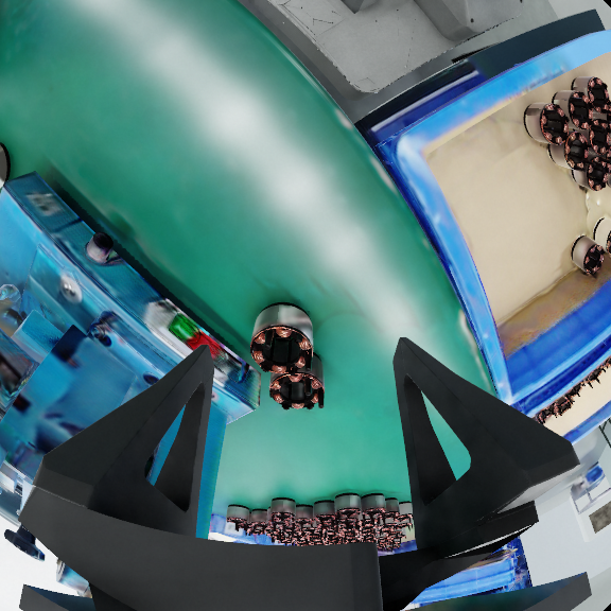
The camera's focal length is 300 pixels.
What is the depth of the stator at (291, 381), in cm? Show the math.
Physical span ≈ 4.7 cm
Edge pixels: (269, 381), (324, 381)
Apparent span = 324 − 269 = 55 px
Distance from the camera = focal length × physical span ÷ apparent span = 300 × 4.7 ÷ 55 = 25.6 cm
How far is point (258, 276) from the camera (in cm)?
22.9
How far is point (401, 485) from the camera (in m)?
0.461
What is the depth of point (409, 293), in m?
0.235
